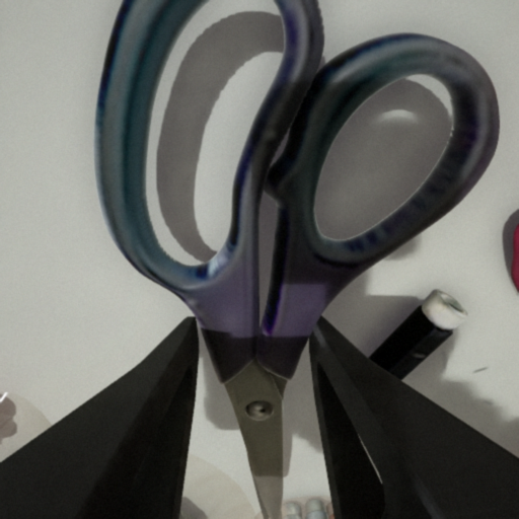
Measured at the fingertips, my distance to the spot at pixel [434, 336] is 3 in.
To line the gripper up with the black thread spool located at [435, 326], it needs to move 3 in right.
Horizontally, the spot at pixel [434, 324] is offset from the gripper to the right.
